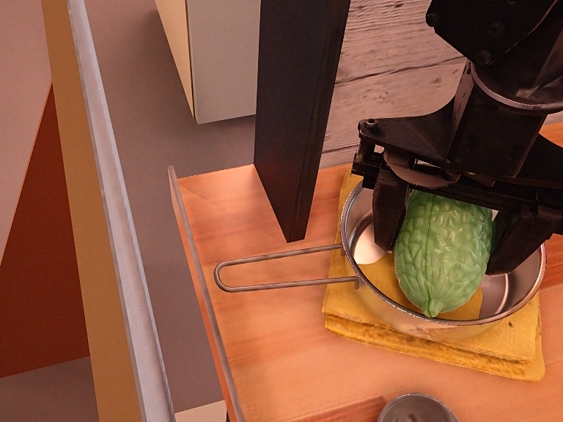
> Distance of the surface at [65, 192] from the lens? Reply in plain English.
The surface at [65, 192] lies at roughly 61.0 cm from the camera.
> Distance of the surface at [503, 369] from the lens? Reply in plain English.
The surface at [503, 369] lies at roughly 30.1 cm from the camera.
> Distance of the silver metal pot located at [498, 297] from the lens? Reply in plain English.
The silver metal pot located at [498, 297] lies at roughly 32.1 cm from the camera.
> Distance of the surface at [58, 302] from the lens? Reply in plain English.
The surface at [58, 302] lies at roughly 74.0 cm from the camera.
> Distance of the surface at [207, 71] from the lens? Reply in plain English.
The surface at [207, 71] lies at roughly 99.5 cm from the camera.
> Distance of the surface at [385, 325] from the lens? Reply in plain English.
The surface at [385, 325] lies at roughly 30.9 cm from the camera.
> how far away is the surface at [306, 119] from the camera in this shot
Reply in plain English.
The z-distance from the camera to the surface at [306, 119] is 28.1 cm.
